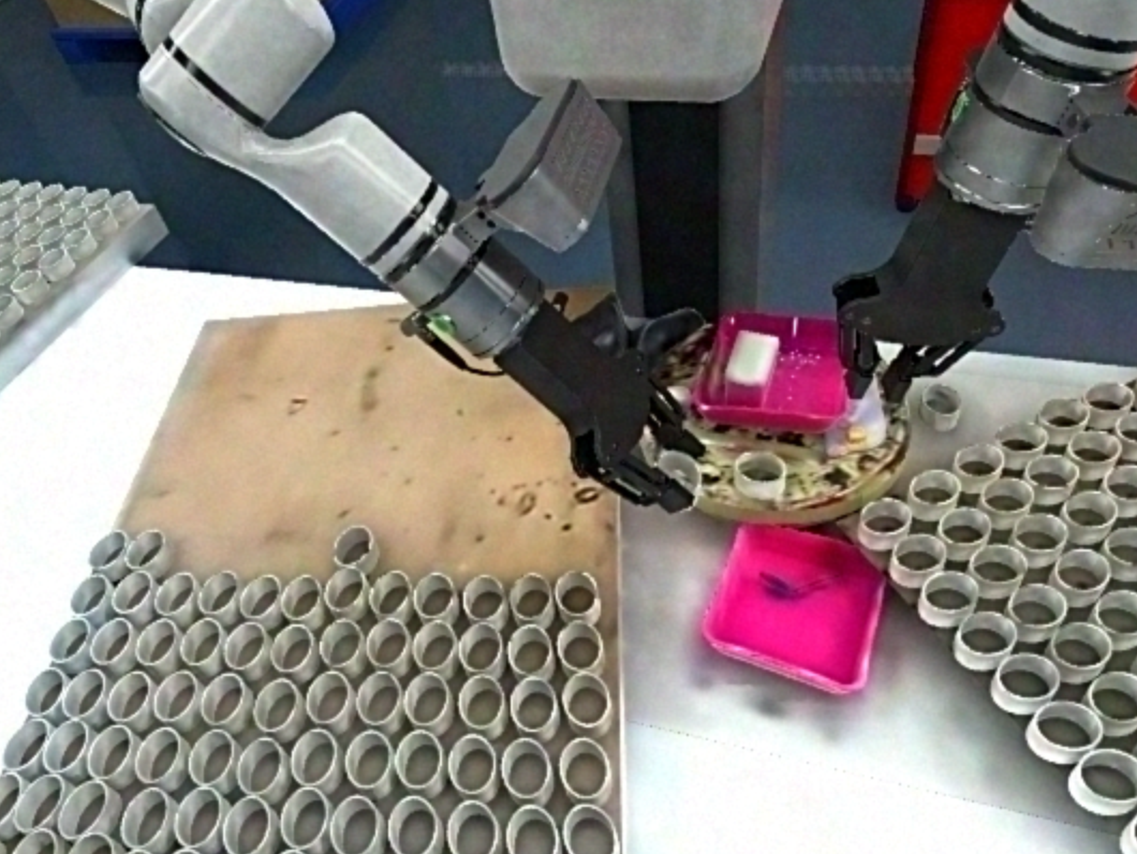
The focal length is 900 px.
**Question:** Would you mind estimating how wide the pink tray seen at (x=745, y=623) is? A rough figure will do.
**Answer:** About 10 cm.

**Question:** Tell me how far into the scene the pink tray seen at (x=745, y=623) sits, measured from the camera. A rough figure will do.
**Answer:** About 61 cm from the camera.

